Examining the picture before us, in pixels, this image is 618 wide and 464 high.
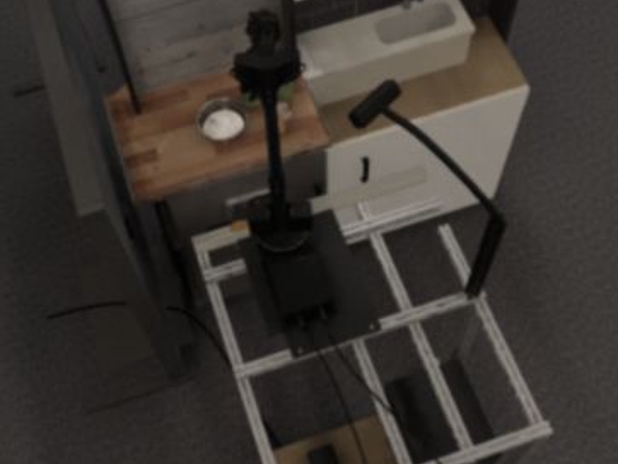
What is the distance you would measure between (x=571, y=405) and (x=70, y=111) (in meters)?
1.320

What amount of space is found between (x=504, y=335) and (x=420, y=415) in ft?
1.729

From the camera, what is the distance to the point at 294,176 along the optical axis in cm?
168.3

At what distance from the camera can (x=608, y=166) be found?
2.261 metres

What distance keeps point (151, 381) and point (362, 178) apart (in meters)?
0.713

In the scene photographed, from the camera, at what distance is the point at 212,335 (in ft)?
6.755

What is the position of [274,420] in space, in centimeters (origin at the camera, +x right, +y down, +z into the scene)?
(-8.4, 45.1, 195.1)

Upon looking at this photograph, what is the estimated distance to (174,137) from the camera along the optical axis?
1.618m

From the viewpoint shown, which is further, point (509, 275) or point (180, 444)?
point (509, 275)

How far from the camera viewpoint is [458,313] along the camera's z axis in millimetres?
2070

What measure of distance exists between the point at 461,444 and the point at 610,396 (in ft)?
2.529

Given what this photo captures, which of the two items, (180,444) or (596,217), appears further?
(596,217)

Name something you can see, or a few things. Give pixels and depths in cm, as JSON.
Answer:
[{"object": "silver metal pan", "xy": [224, 121], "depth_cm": 163.0}]

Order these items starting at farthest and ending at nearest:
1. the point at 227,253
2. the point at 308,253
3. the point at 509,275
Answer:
the point at 509,275 → the point at 227,253 → the point at 308,253

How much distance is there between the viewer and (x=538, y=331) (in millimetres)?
2040

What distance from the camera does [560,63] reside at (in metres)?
2.431

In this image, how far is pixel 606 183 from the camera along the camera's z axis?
2236 mm

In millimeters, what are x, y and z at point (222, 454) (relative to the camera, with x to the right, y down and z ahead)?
(-203, 524, 1915)
